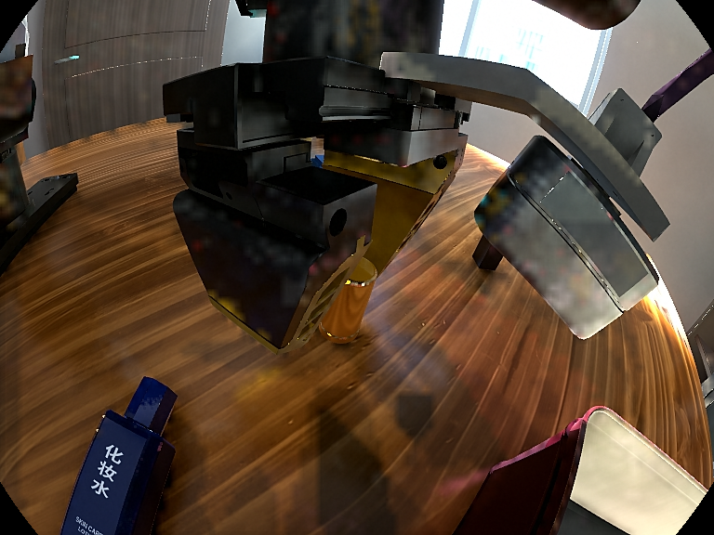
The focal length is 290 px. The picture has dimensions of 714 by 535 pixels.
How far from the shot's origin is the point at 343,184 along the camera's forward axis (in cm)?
6.1

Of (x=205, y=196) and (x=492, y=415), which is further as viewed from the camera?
(x=492, y=415)

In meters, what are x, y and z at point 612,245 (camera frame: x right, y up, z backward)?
(0.046, 0.004, -0.037)

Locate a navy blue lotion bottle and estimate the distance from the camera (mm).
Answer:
[137,471], 55 mm

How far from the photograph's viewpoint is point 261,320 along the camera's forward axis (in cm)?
7.4

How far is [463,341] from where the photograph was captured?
0.156 metres

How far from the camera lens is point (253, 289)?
6.8cm

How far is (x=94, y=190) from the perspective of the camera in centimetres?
20.4

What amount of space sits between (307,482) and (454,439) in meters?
0.066

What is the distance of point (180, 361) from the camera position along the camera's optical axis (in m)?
0.111

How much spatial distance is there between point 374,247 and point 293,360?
2.63 inches

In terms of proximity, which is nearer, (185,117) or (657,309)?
(185,117)

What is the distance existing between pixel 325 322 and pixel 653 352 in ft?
1.106

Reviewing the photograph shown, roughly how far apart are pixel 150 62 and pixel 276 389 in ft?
5.452

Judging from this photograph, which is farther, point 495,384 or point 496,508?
point 495,384

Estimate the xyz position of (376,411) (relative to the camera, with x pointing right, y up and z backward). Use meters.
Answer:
(0.009, -0.063, -0.115)

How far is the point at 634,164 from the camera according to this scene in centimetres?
4.9

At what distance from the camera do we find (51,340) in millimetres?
89
